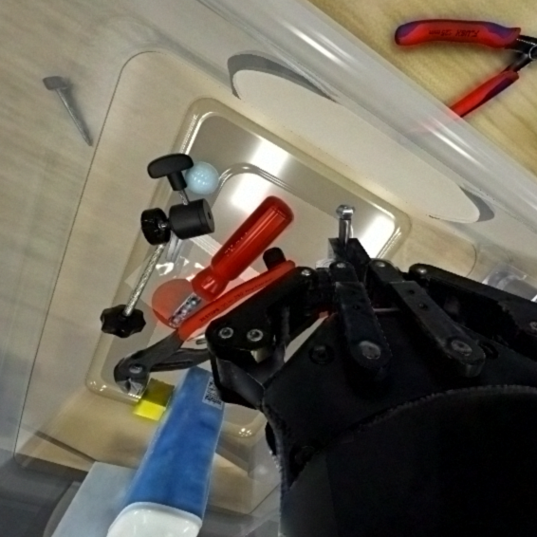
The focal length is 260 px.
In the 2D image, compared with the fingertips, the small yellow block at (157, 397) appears lower.
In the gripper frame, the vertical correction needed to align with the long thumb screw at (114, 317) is 7.8 cm down.
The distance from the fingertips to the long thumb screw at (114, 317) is 21.2 cm.
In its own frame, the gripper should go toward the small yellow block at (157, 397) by 17.8 cm to the left and 18.6 cm down.
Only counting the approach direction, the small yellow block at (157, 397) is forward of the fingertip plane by 4.1 cm.
